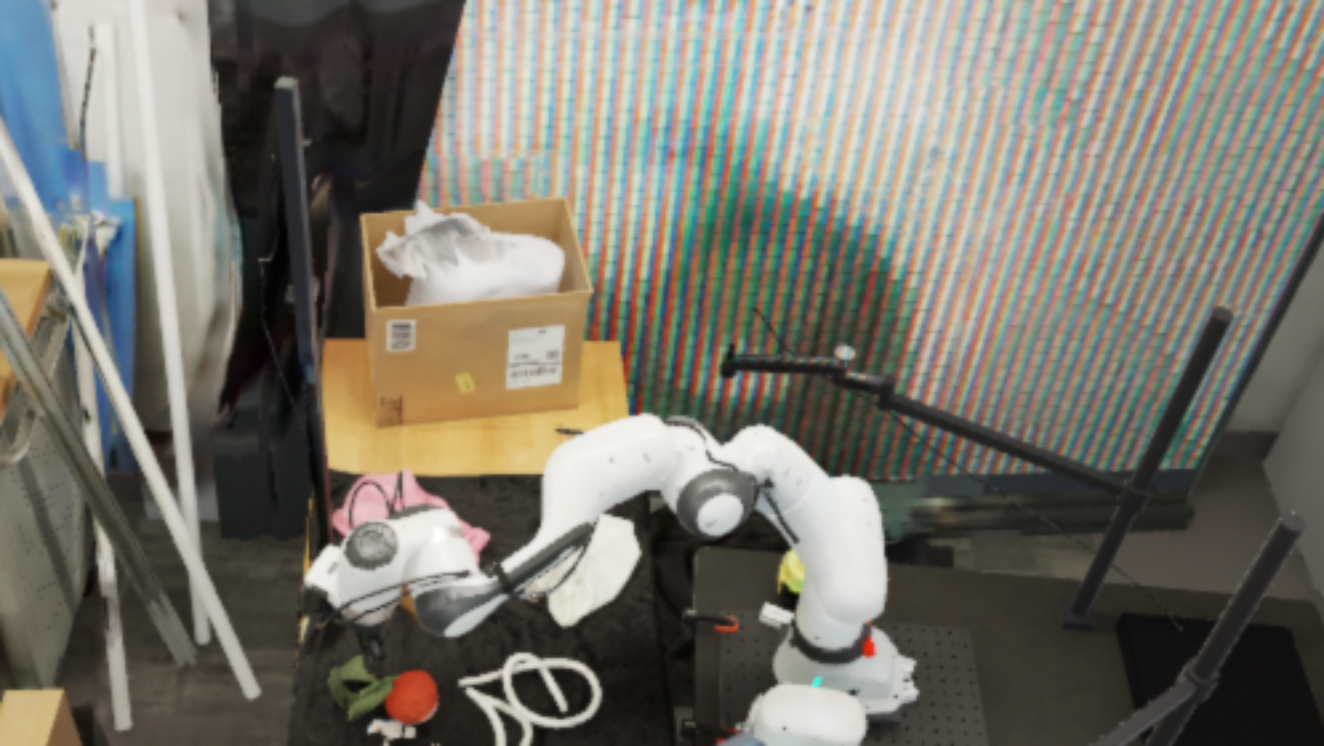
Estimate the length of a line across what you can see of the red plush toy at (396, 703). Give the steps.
Physical size ≈ 17.4 cm
Opposite edges: (330, 687), (434, 713)
Apparent size = √((434 - 330)² + (713 - 687)²) = 107 px
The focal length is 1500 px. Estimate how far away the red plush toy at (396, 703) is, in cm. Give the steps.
Depth = focal length · physical size / apparent size = 1500 · 17.4 / 107 = 243.9 cm
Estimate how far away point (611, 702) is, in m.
2.44
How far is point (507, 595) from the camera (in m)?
2.03
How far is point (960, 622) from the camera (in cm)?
274.4
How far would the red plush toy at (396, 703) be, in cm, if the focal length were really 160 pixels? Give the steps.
Depth = focal length · physical size / apparent size = 160 · 17.4 / 107 = 26.0 cm
